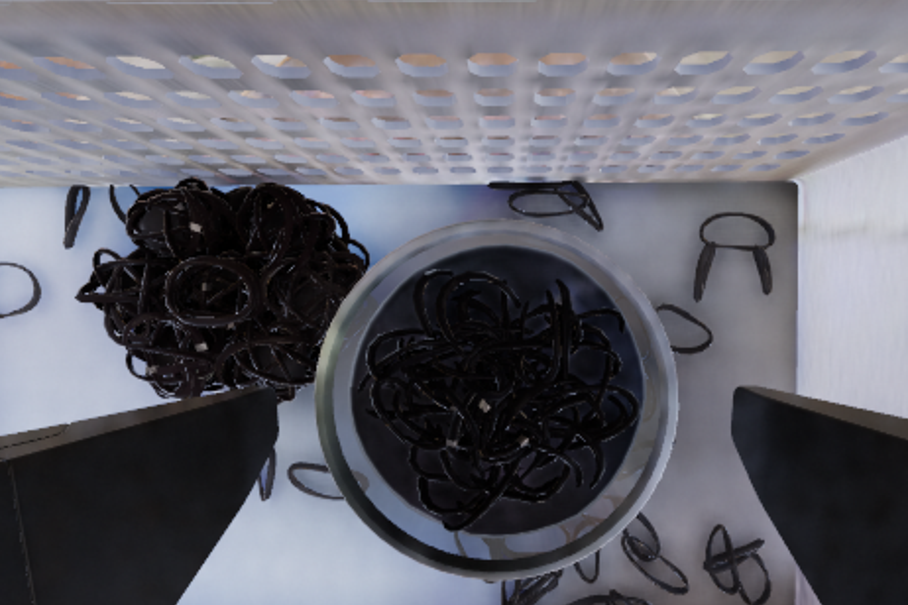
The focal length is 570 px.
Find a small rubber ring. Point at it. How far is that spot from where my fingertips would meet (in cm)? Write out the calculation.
Where the fingertips would meet: pixel (504, 416), depth ≈ 11.0 cm
Small rubber ring: pixel (213, 323), depth ≈ 14.8 cm
Forward = object depth − fingertip depth = 14.8 − 11.0 = 3.8 cm
Right of the fingertips ≈ -7.7 cm
Down from the fingertips ≈ -1.6 cm
Distance = √(forward² + right² + down²) = √(3.8² + (-7.7)² + (-1.6)²) = 8.7 cm
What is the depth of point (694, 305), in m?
0.180
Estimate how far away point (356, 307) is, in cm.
12.4
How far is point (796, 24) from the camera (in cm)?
7.7
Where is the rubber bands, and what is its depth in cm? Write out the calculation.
Position in the image: (474, 439)
Opposite edges: (395, 495), (603, 287)
Size in pixels = √((603 − 395)² + (495 − 287)²) = 294 px
Real size ≈ 6.8 cm
Distance from the camera = focal length × real size ÷ size in pixels = 570 × 6.8 ÷ 294 = 13.2 cm
